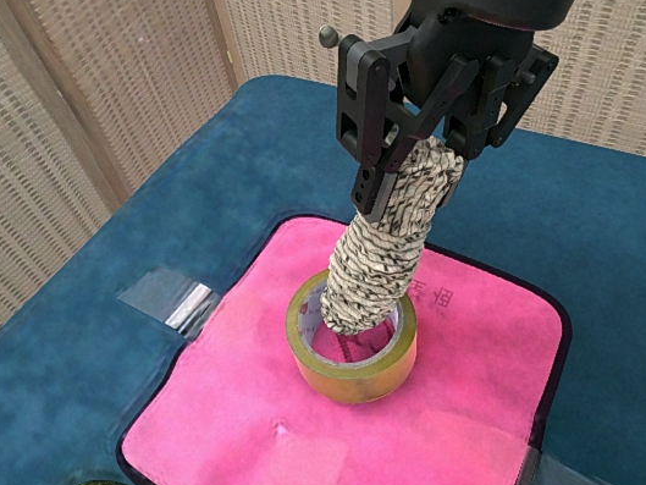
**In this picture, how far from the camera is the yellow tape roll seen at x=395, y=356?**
approximately 0.359 metres

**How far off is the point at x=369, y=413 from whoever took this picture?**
approximately 0.385 metres

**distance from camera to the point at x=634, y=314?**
approximately 0.412 metres

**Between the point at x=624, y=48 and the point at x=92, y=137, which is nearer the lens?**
the point at x=624, y=48

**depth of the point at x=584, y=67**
approximately 0.971 metres

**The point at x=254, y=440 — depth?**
approximately 0.383 metres

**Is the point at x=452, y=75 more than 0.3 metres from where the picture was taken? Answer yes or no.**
no

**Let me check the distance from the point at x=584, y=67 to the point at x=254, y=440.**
approximately 0.963 metres

